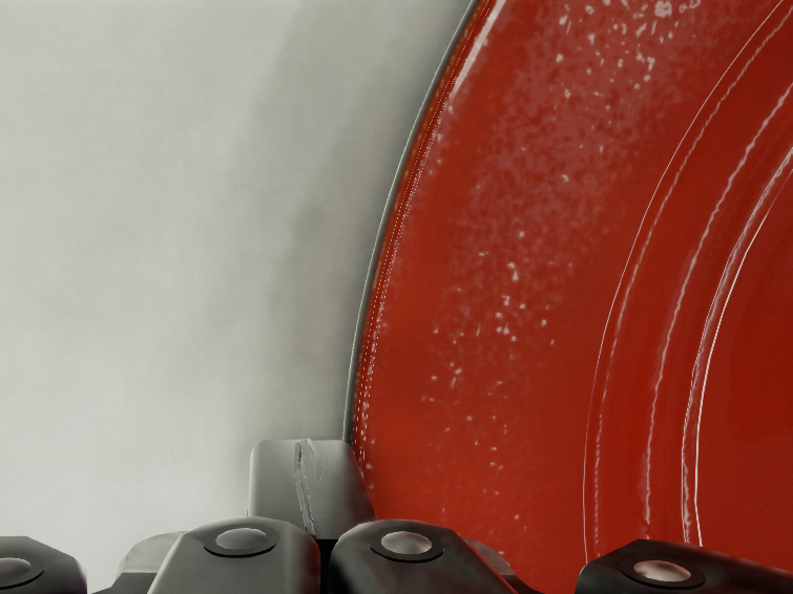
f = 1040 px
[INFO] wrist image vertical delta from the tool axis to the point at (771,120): 0.049 m up.
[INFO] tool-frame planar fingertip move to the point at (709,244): 0.057 m to the right; 0.032 m up.
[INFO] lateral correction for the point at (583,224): Right.
